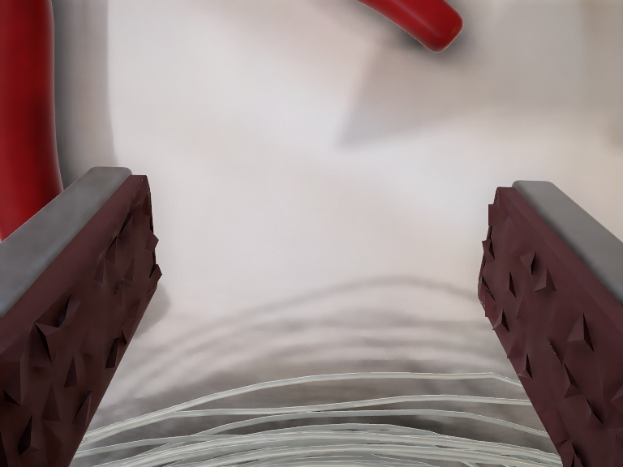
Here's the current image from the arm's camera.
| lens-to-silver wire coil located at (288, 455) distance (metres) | 0.097 |
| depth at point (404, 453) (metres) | 0.101 |
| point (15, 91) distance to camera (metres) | 0.102 |
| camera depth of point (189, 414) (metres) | 0.096 |
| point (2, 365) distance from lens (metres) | 0.039 |
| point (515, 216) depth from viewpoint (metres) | 0.066 |
